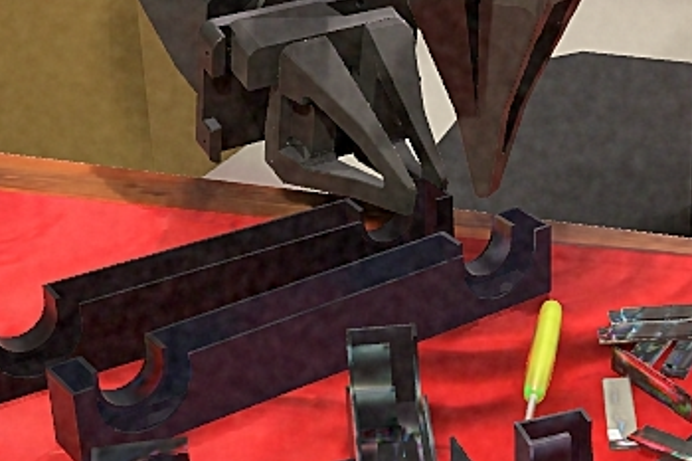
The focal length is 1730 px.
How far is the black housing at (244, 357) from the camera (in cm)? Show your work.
Real size ≈ 19.4 cm
Opposite edges: (53, 423), (551, 251)
Size in pixels = √((551 − 53)² + (423 − 251)²) = 527 px
Depth = focal length × real size ÷ size in pixels = 1730 × 19.4 ÷ 527 = 63.7 cm
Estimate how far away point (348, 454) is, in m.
0.57
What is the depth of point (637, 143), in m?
1.40
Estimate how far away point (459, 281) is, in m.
0.64
